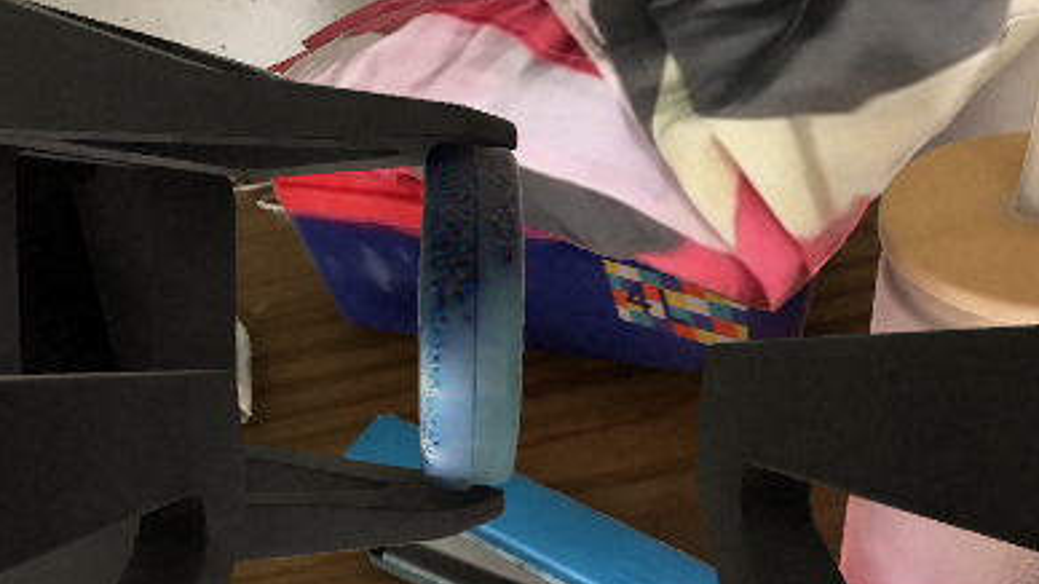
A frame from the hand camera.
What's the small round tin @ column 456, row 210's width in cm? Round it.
1cm
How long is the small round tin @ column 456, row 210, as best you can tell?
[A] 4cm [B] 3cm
[A] 4cm
